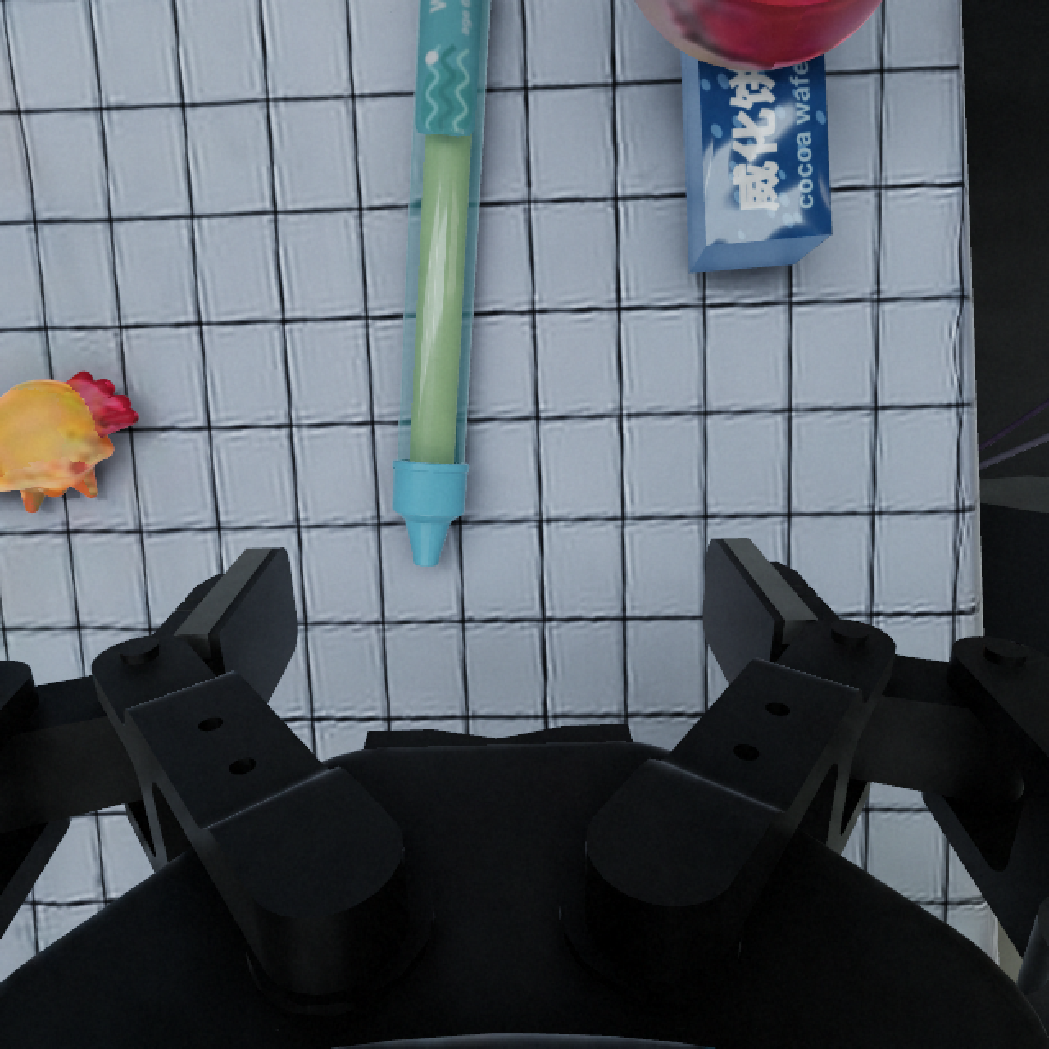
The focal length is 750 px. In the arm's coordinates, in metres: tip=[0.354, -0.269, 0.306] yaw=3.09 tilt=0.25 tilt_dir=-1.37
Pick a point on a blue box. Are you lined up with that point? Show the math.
Blue box: pixel (759, 174)
Spot straight below the gripper: (530, 496)
Error right in the image ~ 0.091 m
Error up in the image ~ 0.125 m
Image right, in the arm's axes = (cos(yaw), sin(yaw)) = (cos(3.09), sin(3.09)) = (-0.999, 0.052)
Image up, in the arm's axes = (-sin(yaw), cos(yaw)) = (-0.052, -0.999)
Move = error right * image right + error up * image up = 0.091 * (-0.999, 0.052) + 0.125 * (-0.052, -0.999) = (-0.097, -0.120) m
Goal = tip + move = (0.354, -0.269) + (-0.097, -0.120) = (0.257, -0.389) m
Length of the move = sqrt((-0.097)**2 + (-0.120)**2) = 0.154 m
Lined up (within 0.02 m)? 0.154 >= 0.02, so no
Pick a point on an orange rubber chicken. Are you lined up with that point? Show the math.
Orange rubber chicken: pixel (35, 425)
Spot straight below the gripper: (530, 496)
Error right in the image ~ -0.210 m
Error up in the image ~ 0.038 m
Image right, in the arm's axes = (cos(yaw), sin(yaw)) = (cos(3.09), sin(3.09)) = (-0.999, 0.052)
Image up, in the arm's axes = (-sin(yaw), cos(yaw)) = (-0.052, -0.999)
Move = error right * image right + error up * image up = -0.210 * (-0.999, 0.052) + 0.038 * (-0.052, -0.999) = (0.208, -0.049) m
Goal = tip + move = (0.354, -0.269) + (0.208, -0.049) = (0.562, -0.318) m
Length of the move = sqrt(0.208**2 + (-0.049)**2) = 0.214 m
Lined up (within 0.02 m)? 0.214 >= 0.02, so no
